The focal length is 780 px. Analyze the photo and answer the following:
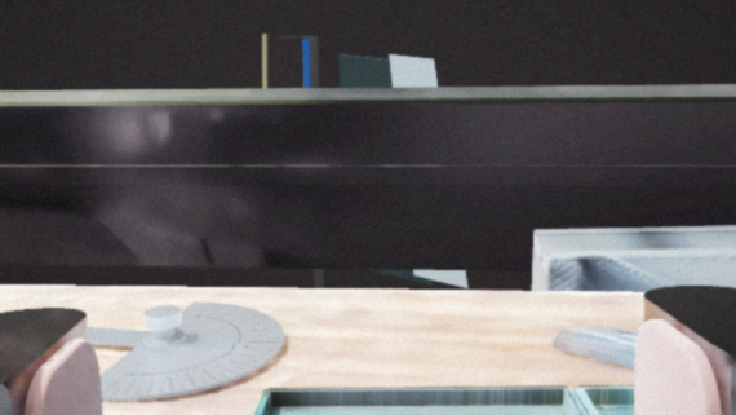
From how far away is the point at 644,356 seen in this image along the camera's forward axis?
12.5 cm

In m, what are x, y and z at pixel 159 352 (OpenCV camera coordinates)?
(-0.078, 0.054, 0.289)

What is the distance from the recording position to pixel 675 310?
12.3 centimetres

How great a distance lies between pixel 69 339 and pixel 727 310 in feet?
0.339

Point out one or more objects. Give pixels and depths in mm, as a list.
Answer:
- protractor [243, 344]: 291 mm

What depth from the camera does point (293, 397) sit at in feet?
0.795

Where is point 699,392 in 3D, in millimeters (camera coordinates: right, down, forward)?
(43, 24, 102)

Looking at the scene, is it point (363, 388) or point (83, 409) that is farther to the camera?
point (363, 388)

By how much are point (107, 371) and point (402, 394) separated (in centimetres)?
10.7

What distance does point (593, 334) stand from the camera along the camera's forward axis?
0.299 m

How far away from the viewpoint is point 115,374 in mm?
270

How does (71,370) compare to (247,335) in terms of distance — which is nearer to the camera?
(71,370)

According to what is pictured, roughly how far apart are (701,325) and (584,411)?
122mm

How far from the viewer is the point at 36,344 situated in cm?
11.5

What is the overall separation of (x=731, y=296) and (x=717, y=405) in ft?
0.118

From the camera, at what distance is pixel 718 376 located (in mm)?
102

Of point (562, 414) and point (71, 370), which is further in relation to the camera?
point (562, 414)

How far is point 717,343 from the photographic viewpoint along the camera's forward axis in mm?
104
